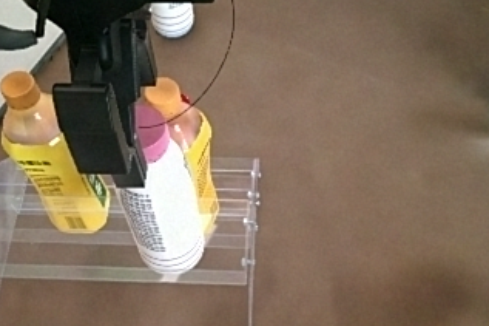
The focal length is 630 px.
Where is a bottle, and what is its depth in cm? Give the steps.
Position in the image: (155, 232)
Edges: (128, 225), (195, 197)
Size in pixels = √((195 − 128)² + (225 − 197)²) = 73 px
Real size ≈ 5.9 cm
Distance from the camera = focal length × real size / size in pixels = 630 × 5.9 / 73 = 50.9 cm
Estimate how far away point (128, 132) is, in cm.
34.5
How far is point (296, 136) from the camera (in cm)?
84.8
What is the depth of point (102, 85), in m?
0.294
